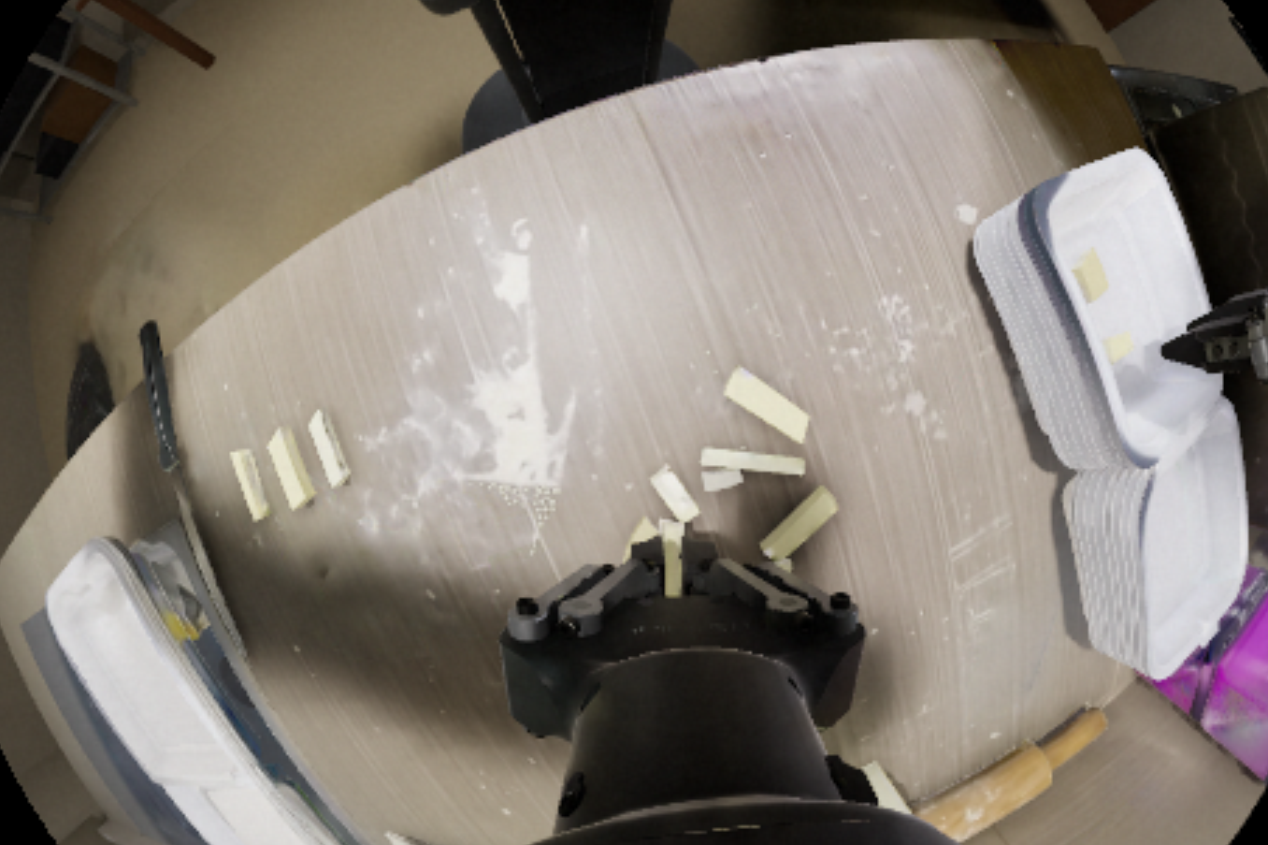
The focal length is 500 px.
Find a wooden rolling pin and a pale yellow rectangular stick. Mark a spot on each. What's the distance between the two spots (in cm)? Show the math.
Wooden rolling pin: at (986, 787), depth ≈ 25.4 cm
Pale yellow rectangular stick: at (820, 498), depth ≈ 24.9 cm
Gap in the image plane ≈ 30.5 cm
Depth gap = 25.4 - 24.9 = 0.5 cm
Straight-line distance = √(gap in the image plane² + depth gap²) = √(30.5² + 0.5²) = 30.5 cm
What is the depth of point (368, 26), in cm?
106.2
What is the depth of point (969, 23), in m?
1.039
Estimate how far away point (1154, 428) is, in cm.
17.1
